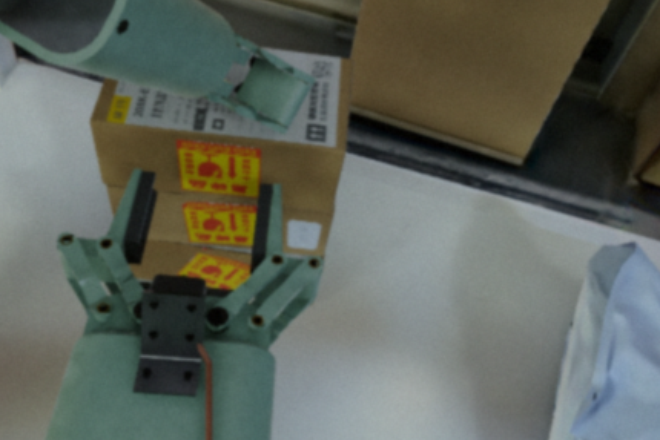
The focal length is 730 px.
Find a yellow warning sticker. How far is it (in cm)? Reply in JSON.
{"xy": [232, 167], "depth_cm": 43.9}
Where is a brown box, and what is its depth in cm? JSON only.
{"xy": [161, 221], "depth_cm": 49.0}
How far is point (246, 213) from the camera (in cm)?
48.1
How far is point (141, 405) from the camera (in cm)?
31.9
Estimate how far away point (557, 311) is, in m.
0.609
